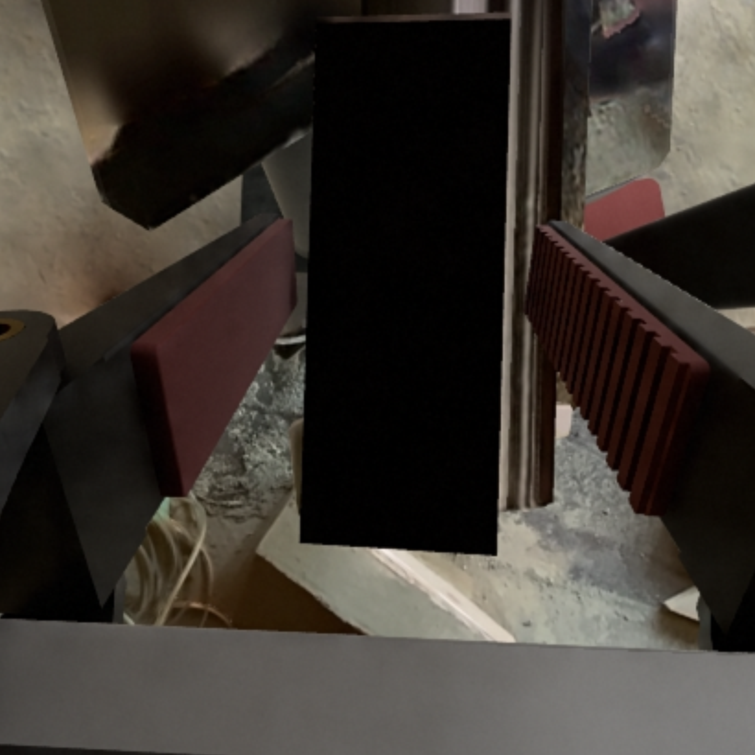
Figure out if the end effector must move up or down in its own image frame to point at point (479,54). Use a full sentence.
In the gripper's camera frame, the direction toward point (479,54) is up.

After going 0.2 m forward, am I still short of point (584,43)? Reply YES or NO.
NO.

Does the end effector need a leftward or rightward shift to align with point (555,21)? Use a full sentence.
To center on point (555,21), the arm must translate right.

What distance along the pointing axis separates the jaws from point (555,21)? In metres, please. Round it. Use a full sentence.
Only counting the approach direction, point (555,21) is forward of the fingertip plane by 0.05 m.

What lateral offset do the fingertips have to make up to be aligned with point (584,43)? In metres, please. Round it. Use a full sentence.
The lateral move that lines the hand up with point (584,43) is 0.07 m right.

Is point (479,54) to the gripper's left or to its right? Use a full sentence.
With respect to the fingers, point (479,54) is located on the right.

